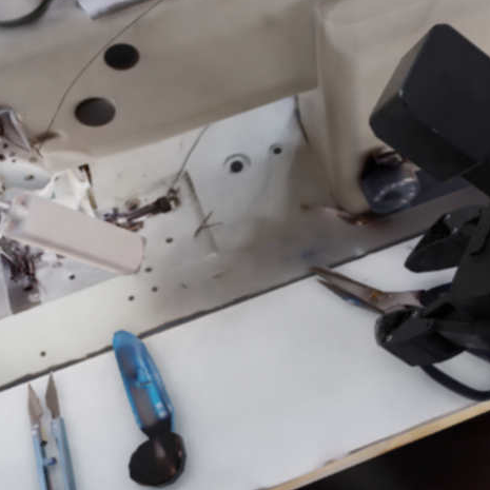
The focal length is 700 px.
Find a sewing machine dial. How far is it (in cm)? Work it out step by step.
Location: (381, 190)
Endpoints: (364, 197), (413, 170)
Span in pixels = √((413 - 364)² + (197 - 170)²) = 56 px
Physical span ≈ 3.9 cm
Distance from the camera = focal length · physical span / span in pixels = 700 · 3.9 / 56 = 48.8 cm
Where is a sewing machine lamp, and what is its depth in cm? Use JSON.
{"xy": [64, 228], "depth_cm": 39.7}
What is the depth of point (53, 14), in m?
0.346
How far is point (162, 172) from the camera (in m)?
0.583
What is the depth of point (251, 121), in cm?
59.9
